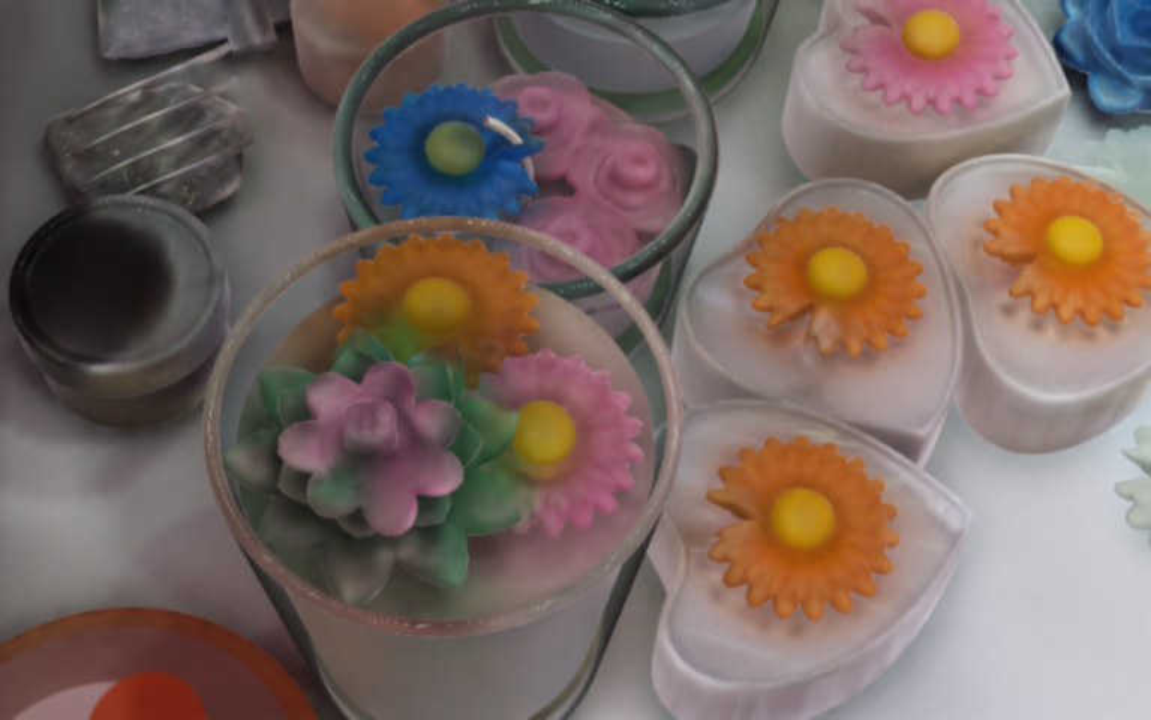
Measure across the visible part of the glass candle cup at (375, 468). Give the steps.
True size: about 5.5 cm
Opposite edges: (205, 468), (678, 468)
Size in the image = 678 - 205 = 473 px
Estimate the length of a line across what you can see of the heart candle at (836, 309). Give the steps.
True size: about 4.3 cm
Opposite edges: (692, 272), (963, 342)
Size in the image = sqrt((963 - 692)^2 + (342 - 272)^2) = 280 px
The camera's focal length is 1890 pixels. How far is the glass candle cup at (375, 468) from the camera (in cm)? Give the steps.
Depth = focal length * true size / size in the image = 1890 * 5.5 / 473 = 22.0 cm
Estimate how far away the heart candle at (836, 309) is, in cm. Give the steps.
Depth = focal length * true size / size in the image = 1890 * 4.3 / 280 = 29.0 cm
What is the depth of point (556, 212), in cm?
28.8
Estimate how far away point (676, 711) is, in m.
0.271
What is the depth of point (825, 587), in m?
0.261
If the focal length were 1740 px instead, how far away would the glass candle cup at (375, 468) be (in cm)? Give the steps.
Depth = focal length * true size / size in the image = 1740 * 5.5 / 473 = 20.2 cm
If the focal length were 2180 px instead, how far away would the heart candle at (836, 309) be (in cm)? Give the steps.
Depth = focal length * true size / size in the image = 2180 * 4.3 / 280 = 33.5 cm
